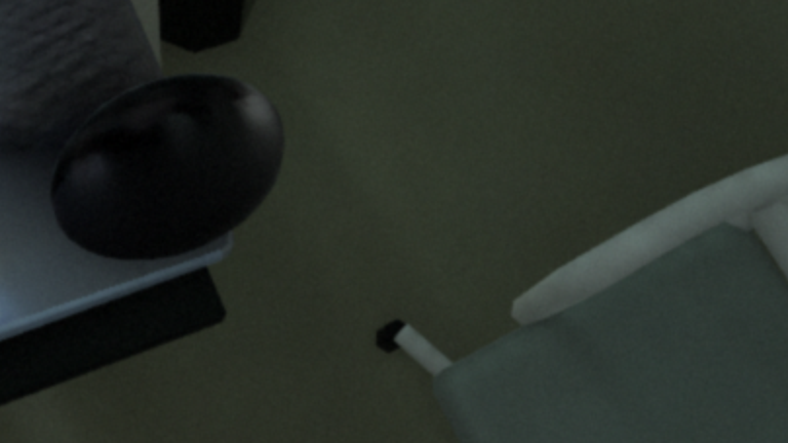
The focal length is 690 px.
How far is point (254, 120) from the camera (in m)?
0.27
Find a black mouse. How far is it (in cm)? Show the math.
Position in the image: (194, 174)
Endpoints: (56, 222), (278, 111)
Apparent size = √((278 − 56)² + (222 − 111)²) = 248 px
Real size ≈ 9.5 cm
Distance from the camera = focal length × real size ÷ apparent size = 690 × 9.5 ÷ 248 = 26.4 cm
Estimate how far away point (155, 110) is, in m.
0.26
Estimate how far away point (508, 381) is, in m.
0.72
